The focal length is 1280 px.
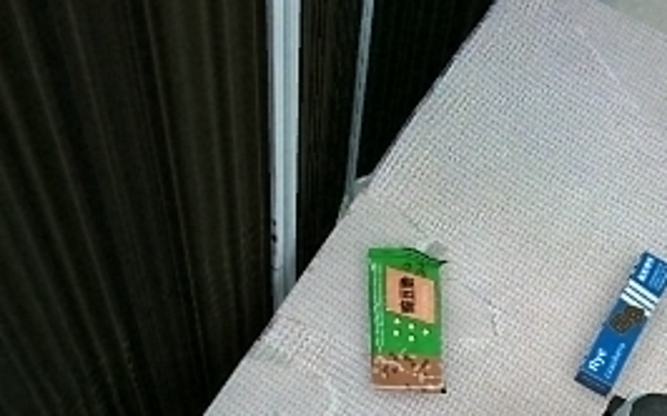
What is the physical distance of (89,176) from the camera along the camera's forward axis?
1227 mm

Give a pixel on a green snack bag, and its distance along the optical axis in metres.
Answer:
(414, 324), 1.748 metres

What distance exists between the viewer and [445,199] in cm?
187.0

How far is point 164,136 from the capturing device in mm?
1288

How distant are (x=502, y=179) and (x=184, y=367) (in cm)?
53.9

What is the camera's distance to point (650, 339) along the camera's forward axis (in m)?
1.779

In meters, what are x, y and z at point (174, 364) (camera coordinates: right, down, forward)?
(-0.224, 0.220, 1.786)

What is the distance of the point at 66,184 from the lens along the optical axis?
1.204 metres

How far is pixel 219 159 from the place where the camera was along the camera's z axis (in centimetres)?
142.6

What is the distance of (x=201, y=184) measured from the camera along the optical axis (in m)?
1.440

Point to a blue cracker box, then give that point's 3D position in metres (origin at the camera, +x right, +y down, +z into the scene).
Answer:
(638, 296), at (0.418, 0.123, 1.758)

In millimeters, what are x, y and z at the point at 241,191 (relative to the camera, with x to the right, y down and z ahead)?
(-110, -19, 1544)

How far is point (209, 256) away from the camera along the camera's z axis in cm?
160.6

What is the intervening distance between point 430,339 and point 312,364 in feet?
0.540

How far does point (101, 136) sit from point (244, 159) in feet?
1.029
